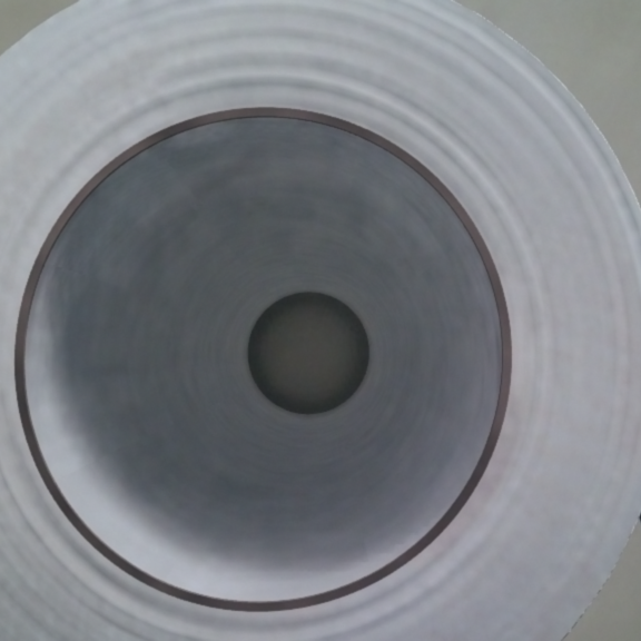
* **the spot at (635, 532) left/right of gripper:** Right.
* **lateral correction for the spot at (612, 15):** 123 mm to the right.
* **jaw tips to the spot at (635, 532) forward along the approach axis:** 98 mm.
